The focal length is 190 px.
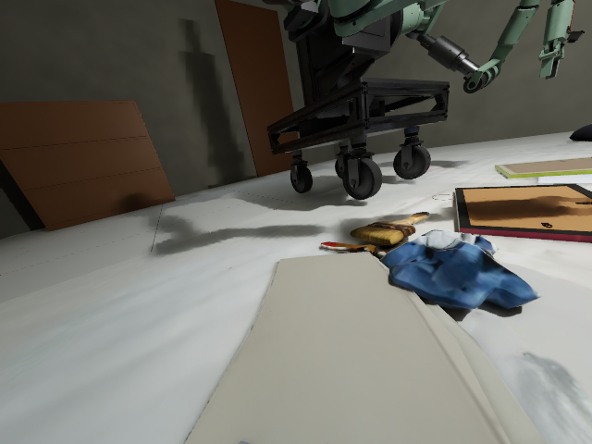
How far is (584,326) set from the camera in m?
0.198

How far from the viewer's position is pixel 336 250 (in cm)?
42.8

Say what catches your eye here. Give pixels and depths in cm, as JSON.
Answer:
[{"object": "wide wooden brush", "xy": [391, 231], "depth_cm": 39.9}, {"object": "red tipped paint brush", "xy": [350, 247], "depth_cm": 41.4}]

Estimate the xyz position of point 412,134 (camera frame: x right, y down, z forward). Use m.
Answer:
(0.491, -0.370, 0.803)

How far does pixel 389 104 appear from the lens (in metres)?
0.914

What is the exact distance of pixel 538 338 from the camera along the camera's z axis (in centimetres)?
19.6

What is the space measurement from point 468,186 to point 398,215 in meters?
0.366

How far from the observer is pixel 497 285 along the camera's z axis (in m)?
0.228

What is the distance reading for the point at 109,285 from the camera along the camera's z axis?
0.475m

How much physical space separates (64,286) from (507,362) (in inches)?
35.45

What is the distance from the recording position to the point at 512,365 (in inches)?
7.03

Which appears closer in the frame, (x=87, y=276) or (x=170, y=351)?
(x=170, y=351)

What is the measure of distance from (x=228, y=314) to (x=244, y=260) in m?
0.173

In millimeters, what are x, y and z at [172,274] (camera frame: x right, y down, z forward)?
(-306, 129, 470)

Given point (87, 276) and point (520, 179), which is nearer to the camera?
point (87, 276)

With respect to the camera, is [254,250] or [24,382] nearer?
[24,382]

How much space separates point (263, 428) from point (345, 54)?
0.967m

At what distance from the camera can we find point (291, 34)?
25.70 inches
